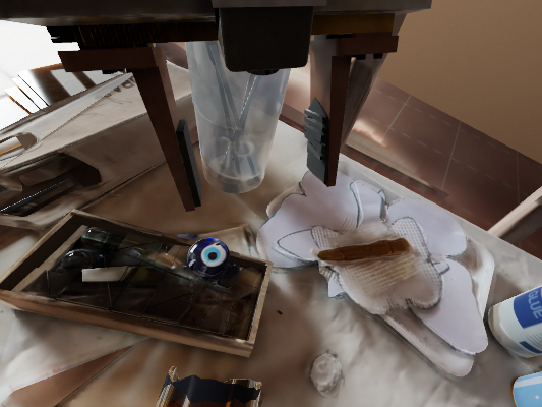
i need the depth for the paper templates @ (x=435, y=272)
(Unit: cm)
33.3
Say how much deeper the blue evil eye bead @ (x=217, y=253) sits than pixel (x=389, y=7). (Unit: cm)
18.1
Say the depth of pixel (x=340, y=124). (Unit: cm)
12.4
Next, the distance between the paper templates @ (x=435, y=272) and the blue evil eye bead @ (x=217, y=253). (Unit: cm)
27.6
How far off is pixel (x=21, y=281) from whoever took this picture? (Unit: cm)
26.3
